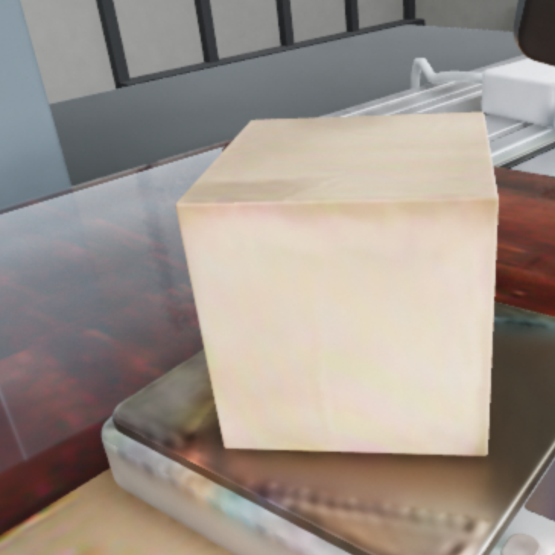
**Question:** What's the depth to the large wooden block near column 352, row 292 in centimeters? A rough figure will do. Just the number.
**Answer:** 14

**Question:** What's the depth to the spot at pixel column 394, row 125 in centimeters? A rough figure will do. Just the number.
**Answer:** 17

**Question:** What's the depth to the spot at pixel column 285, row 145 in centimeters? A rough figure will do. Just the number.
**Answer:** 16

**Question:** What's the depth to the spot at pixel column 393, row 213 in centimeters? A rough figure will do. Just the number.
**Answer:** 13

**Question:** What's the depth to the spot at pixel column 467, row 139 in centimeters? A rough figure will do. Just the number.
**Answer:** 15

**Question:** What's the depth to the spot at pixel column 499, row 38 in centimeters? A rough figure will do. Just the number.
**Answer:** 110

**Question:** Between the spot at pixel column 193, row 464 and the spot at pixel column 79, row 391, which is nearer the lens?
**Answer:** spot at pixel column 193, row 464

